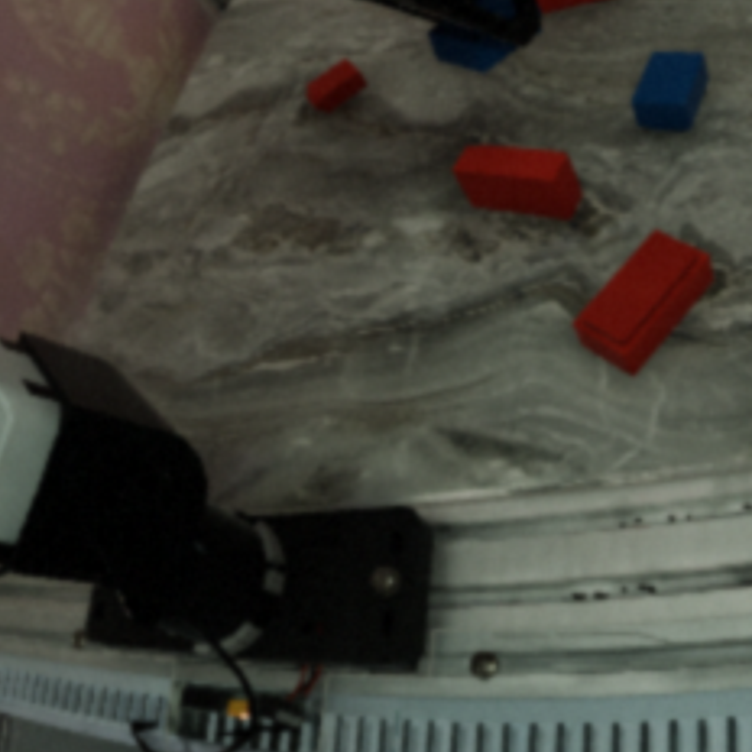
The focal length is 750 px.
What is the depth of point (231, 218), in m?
0.521
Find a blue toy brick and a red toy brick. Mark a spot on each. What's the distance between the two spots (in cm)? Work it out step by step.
Blue toy brick: at (662, 89), depth ≈ 38.9 cm
Red toy brick: at (481, 179), depth ≈ 40.0 cm
Gap in the image plane ≈ 11.4 cm
Depth gap = 40.0 − 38.9 = 1.1 cm
Straight-line distance = √(gap in the image plane² + depth gap²) = √(11.4² + 1.1²) = 11.5 cm
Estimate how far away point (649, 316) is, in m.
0.325
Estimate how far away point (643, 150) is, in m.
0.405
